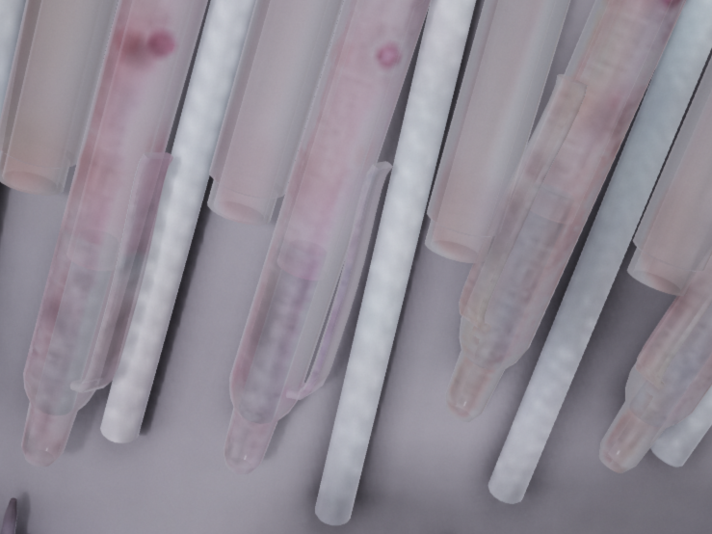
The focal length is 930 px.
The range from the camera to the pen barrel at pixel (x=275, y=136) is 12 cm.
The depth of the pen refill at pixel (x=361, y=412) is 14 cm.
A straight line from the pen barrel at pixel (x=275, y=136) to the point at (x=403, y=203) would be 2 cm long.
